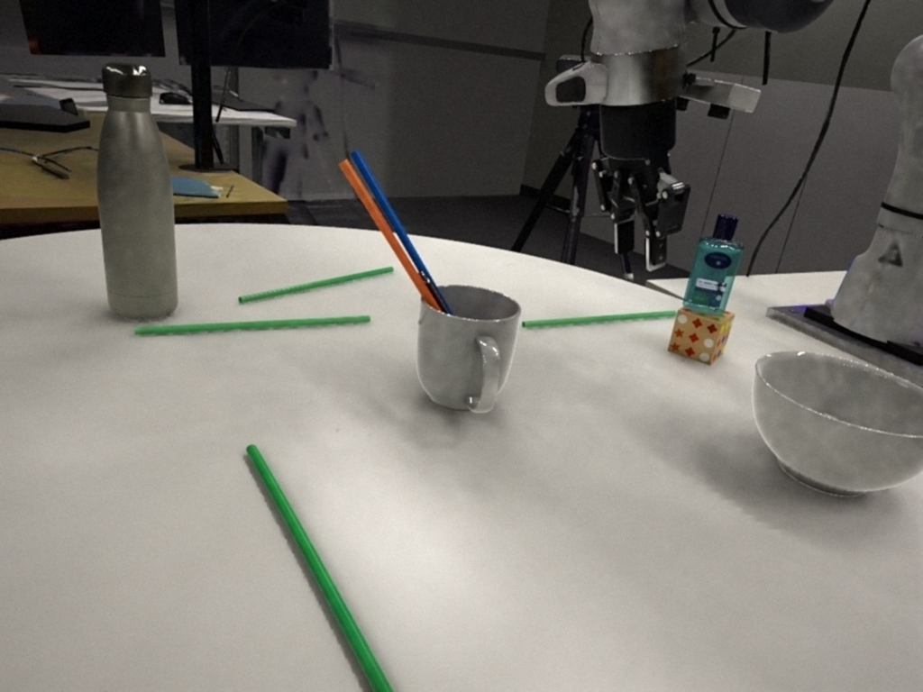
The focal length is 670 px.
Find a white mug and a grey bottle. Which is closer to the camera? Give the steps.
White mug: pixel (474, 374), depth ≈ 58.5 cm
Grey bottle: pixel (142, 262), depth ≈ 68.9 cm
Compare the depths: 58.5 < 68.9
Answer: white mug
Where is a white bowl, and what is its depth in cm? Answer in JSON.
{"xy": [811, 438], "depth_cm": 52.3}
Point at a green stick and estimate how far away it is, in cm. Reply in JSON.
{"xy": [550, 322], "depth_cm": 84.5}
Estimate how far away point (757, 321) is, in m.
0.98
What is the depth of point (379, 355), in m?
0.71
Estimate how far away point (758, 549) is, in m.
0.48
